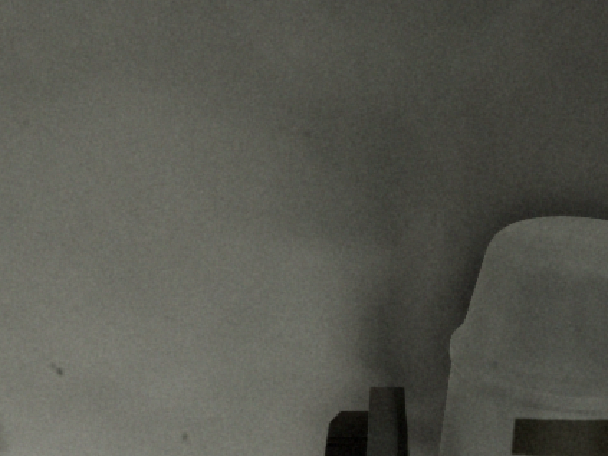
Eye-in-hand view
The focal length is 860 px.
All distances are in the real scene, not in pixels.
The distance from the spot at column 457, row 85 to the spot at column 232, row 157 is 1.7 inches.
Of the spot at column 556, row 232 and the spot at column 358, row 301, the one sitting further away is the spot at column 358, row 301.
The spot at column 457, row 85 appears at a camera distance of 6.0 inches.
